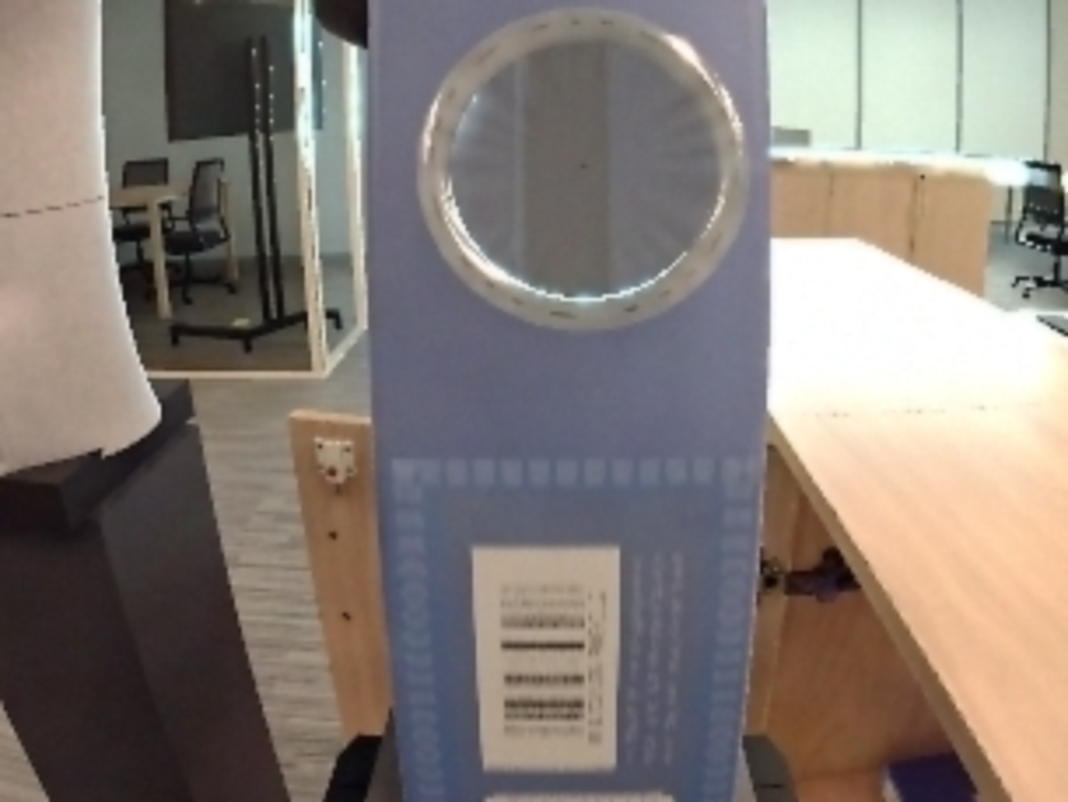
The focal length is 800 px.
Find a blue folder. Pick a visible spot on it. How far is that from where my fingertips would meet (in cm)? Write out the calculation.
Where the fingertips would meet: at (561, 773), depth ≈ 10.5 cm
Blue folder: at (565, 278), depth ≈ 7.0 cm
Forward = object depth − fingertip depth = 7.0 − 10.5 = -3.5 cm
Right of the fingertips ≈ 0.1 cm
Down from the fingertips ≈ -7.1 cm
Distance = √(forward² + right² + down²) = √((-3.5)² + 0.1² + (-7.1)²) = 7.9 cm
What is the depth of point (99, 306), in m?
0.40
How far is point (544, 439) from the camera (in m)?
0.07
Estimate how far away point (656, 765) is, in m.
0.07
